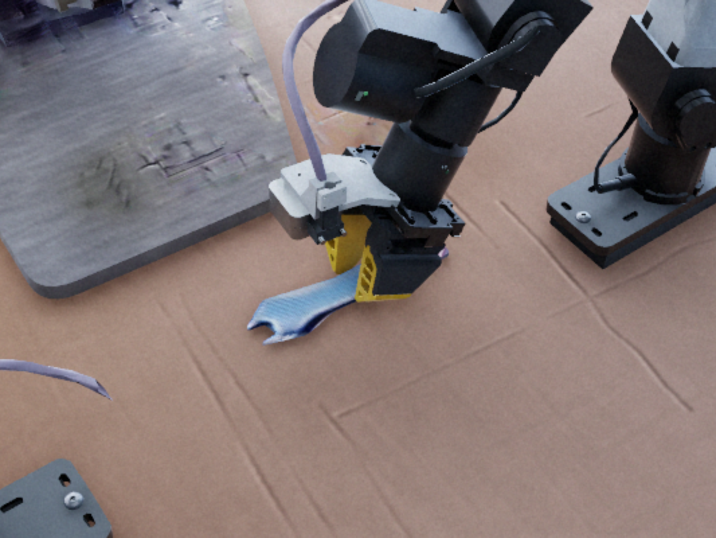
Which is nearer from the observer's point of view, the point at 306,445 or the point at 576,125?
the point at 306,445

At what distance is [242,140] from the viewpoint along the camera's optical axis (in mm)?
943

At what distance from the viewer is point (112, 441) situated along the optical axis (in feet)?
2.48

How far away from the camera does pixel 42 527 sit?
2.224ft

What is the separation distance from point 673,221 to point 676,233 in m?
0.01

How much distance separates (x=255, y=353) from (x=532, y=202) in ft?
0.91

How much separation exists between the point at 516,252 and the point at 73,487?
1.292ft

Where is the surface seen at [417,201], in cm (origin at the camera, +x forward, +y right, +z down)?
(77.8, 4.2, -4.8)

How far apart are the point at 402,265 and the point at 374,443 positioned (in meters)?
0.13

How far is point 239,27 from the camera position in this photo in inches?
41.38

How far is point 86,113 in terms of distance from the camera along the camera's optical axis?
0.96m

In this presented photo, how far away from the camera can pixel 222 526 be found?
71.5 cm

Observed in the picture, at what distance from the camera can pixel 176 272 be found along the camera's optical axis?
86.2cm

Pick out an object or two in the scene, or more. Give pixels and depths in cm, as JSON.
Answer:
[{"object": "blue spanner", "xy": [305, 308], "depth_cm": 83.2}]

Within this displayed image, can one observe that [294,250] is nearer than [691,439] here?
No

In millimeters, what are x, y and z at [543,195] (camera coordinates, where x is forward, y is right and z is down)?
(929, 158, -62)

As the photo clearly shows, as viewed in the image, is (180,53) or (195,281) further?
(180,53)

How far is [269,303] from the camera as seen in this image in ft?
2.74
